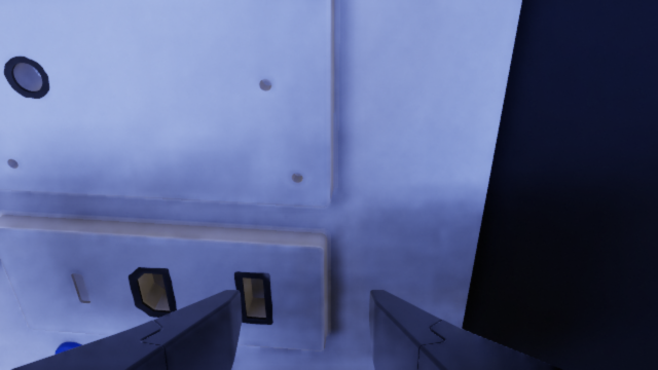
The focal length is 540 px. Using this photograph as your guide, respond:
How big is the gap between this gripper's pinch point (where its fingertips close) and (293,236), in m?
0.032

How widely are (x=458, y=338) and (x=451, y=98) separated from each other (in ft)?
0.249

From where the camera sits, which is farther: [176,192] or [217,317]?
[176,192]

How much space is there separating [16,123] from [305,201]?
90 millimetres

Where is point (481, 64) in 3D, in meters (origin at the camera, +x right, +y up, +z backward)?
(0.042, 0.033, -0.147)

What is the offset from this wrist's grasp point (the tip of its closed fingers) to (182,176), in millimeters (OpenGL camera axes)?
(-38, 36, -14)

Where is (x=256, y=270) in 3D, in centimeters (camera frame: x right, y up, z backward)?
(-2.5, -2.9, -18.2)

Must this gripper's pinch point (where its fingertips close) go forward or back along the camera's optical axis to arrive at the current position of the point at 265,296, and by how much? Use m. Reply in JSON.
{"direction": "forward", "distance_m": 0.037}

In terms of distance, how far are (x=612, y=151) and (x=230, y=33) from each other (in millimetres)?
118

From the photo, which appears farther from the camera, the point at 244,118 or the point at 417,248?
the point at 417,248

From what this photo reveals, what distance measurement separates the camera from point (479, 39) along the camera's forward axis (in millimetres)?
144

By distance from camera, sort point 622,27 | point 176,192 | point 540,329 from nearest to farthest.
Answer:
point 622,27, point 176,192, point 540,329

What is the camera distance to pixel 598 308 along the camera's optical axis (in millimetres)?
197

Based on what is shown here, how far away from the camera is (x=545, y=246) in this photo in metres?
0.184

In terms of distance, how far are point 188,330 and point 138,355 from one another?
1.7cm

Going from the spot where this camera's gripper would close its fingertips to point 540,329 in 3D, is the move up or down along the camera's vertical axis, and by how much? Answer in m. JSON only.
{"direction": "down", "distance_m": 0.022}

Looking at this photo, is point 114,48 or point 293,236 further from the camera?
point 293,236

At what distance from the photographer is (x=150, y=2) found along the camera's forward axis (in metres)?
0.138

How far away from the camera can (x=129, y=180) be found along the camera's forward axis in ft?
0.550

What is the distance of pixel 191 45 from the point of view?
0.469 ft

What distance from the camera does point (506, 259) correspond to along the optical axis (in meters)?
0.189

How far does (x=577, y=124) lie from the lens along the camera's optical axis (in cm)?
16.0

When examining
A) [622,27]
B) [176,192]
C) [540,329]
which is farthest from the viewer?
[540,329]

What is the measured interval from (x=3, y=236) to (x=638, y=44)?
0.209 metres

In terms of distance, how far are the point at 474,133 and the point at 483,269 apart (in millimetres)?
59

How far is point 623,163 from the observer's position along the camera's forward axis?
16.6 cm

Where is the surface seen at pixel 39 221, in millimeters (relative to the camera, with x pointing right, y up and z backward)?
(-101, -13, -187)
